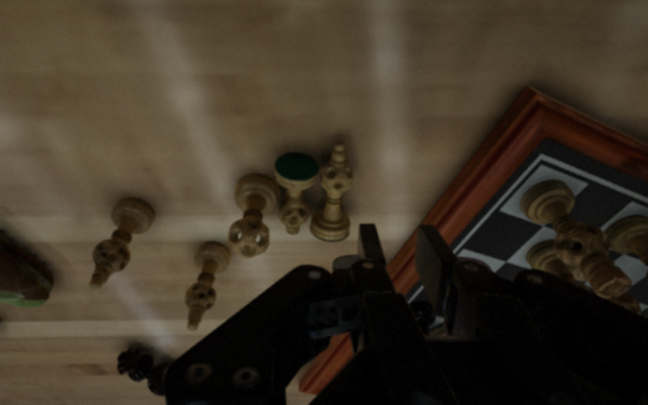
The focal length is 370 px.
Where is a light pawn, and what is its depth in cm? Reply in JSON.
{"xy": [127, 222], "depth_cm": 25.1}
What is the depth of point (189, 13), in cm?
18.8
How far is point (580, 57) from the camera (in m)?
0.207
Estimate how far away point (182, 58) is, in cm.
20.2
